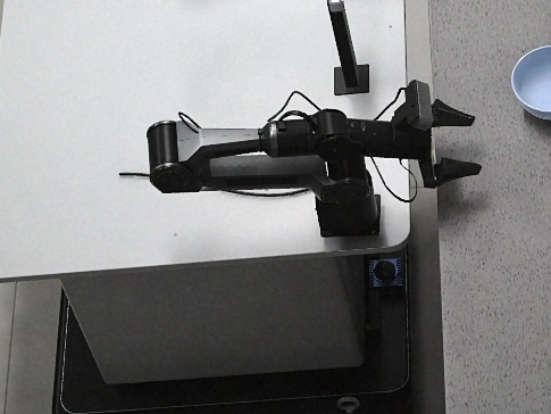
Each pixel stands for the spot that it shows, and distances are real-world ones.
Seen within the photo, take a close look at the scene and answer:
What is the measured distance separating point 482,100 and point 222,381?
91.3 cm

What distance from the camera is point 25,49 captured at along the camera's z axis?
154.96 inches

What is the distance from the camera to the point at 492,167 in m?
3.503

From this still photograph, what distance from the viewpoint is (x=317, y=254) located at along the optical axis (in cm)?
359.5

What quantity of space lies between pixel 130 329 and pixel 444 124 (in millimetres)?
842

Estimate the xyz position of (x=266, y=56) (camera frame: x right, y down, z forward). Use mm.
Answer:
(-16, -258, 3838)

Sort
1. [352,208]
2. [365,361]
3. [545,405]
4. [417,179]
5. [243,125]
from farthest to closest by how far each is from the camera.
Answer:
[417,179] → [365,361] → [243,125] → [352,208] → [545,405]

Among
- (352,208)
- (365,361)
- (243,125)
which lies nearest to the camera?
(352,208)

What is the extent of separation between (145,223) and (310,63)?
408mm

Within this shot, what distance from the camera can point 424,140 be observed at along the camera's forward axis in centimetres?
341.0

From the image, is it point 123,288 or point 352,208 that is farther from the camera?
point 123,288

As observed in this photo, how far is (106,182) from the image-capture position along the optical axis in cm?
374.0

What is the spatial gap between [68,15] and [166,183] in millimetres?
668

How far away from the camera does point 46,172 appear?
377.3 cm

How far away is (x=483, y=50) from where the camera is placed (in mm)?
3638

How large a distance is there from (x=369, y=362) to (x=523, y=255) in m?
0.835

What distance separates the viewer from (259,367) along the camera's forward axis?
4158 millimetres

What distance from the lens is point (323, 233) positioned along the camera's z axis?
3.577m

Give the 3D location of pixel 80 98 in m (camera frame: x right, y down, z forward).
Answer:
(-0.336, -0.187, 3.853)

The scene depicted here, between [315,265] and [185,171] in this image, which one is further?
[315,265]

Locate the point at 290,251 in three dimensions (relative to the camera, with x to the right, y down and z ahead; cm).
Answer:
(2.4, 7.2, 360.0)

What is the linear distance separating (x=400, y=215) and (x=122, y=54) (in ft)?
2.025

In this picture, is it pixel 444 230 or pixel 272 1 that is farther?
pixel 272 1
